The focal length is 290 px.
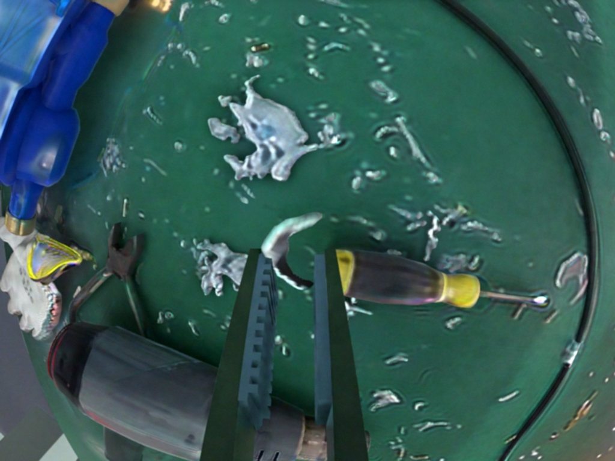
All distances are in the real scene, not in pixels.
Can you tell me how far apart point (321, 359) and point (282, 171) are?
0.115 metres

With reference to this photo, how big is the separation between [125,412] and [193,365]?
0.058m

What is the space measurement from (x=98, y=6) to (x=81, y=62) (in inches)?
1.52

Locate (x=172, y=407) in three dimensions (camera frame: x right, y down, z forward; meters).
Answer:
(-0.081, 0.106, 0.139)

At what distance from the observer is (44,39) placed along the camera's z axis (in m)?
0.083

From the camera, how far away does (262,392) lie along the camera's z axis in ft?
0.206

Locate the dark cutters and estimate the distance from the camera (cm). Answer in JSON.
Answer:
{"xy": [119, 266], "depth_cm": 18.0}

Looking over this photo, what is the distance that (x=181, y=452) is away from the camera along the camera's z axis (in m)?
0.136

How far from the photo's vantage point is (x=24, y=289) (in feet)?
0.625

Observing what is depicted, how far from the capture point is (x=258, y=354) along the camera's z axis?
0.199 ft

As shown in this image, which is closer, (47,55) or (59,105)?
(47,55)

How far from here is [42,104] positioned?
0.379 feet

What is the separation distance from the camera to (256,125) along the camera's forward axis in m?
0.152

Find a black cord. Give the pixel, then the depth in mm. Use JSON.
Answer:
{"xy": [569, 357], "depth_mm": 169}

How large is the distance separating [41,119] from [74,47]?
49mm

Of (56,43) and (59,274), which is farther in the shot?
(59,274)

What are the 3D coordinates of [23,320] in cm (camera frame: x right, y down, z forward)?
(-33.2, 10.6, 21.1)

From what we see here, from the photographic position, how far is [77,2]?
0.089 m

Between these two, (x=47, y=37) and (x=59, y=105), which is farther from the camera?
(x=59, y=105)
